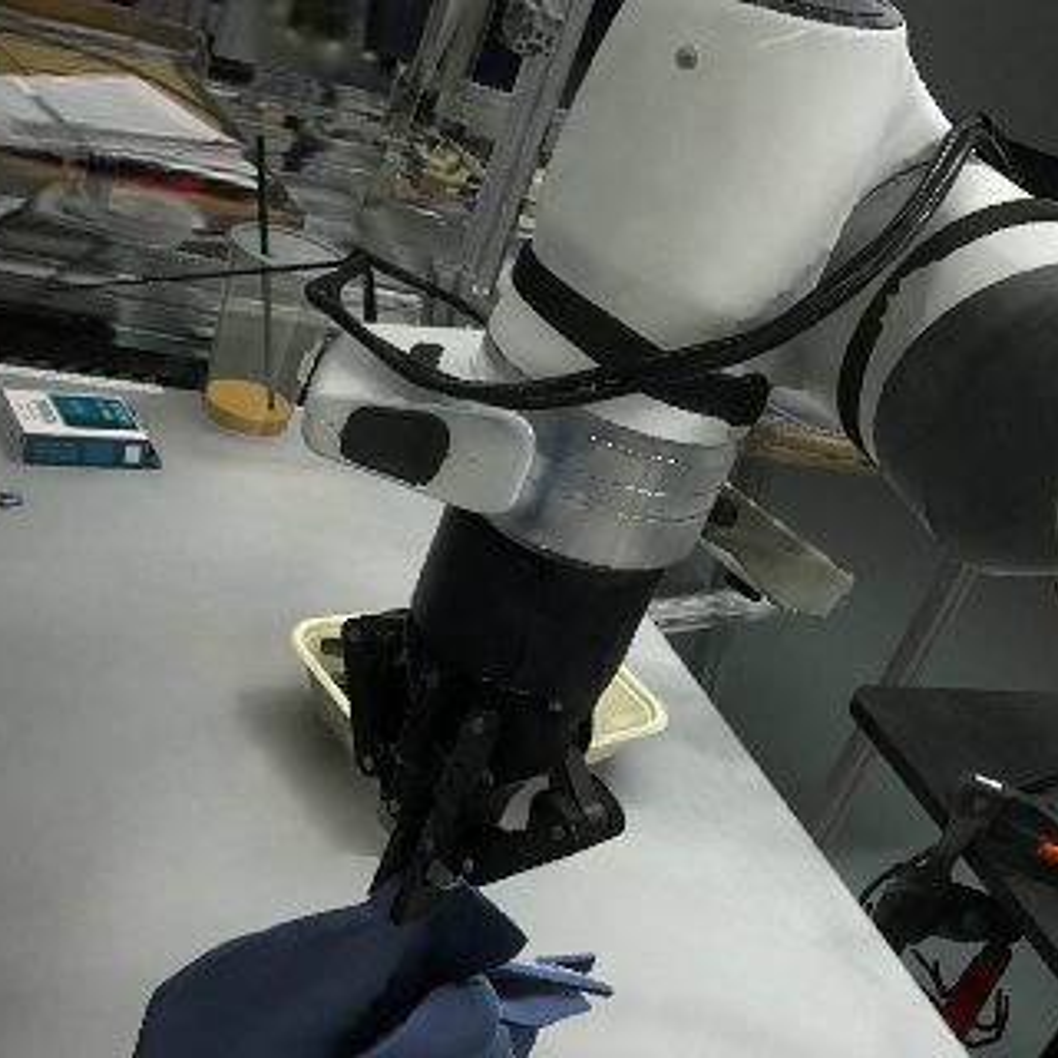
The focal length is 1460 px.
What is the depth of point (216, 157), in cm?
143.9
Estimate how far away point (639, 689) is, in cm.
98.7
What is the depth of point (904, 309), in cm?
42.0
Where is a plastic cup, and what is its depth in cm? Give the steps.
Pixel: (269, 325)
Opposite edges: (211, 347), (313, 366)
Size in the image = √((313 − 211)² + (366 − 347)²) = 104 px
Physical size ≈ 7.7 cm
Depth = focal length × physical size / size in the image = 1460 × 7.7 / 104 = 108.1 cm
